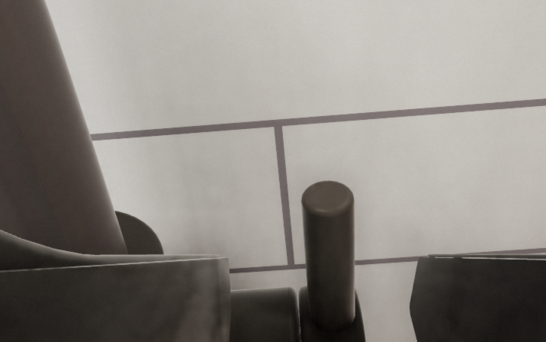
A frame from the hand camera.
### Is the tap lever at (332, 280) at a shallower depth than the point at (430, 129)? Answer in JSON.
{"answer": true}

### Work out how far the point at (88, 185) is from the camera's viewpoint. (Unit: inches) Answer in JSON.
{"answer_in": 3.1}

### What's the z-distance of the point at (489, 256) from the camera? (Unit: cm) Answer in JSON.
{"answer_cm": 6.4}

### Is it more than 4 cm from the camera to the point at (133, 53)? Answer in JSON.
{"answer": true}

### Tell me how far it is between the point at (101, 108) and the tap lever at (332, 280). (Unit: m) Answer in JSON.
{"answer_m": 0.051}

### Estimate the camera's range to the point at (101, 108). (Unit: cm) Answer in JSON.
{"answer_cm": 10.5}

